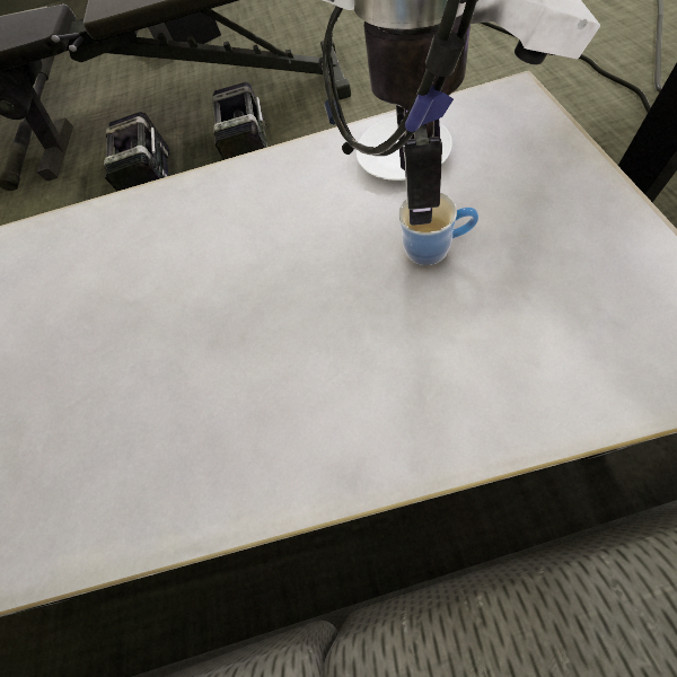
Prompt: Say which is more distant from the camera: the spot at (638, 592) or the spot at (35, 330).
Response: The farther one is the spot at (35, 330).

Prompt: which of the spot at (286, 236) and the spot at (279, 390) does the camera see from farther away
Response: That's the spot at (286, 236).

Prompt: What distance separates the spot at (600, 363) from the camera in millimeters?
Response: I'd say 354 millimetres.

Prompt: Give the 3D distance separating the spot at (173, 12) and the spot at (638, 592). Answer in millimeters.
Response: I get 1603 millimetres.

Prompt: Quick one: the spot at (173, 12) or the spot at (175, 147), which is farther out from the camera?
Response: Probably the spot at (175, 147).

